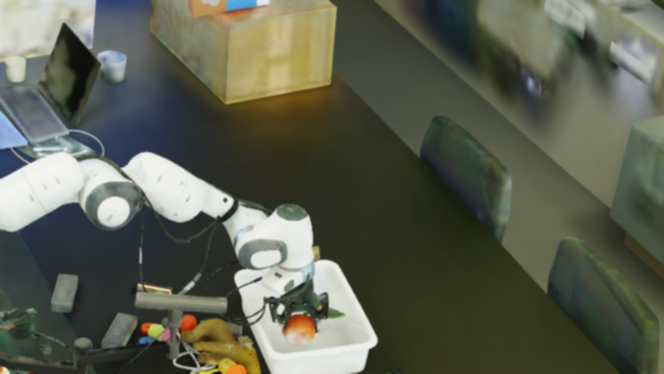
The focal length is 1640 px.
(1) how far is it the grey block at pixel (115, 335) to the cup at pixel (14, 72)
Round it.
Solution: 1.3 m
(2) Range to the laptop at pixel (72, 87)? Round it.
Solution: 4.8 m
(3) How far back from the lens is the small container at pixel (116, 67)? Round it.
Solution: 5.0 m
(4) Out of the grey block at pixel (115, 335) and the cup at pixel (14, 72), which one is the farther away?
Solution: the cup
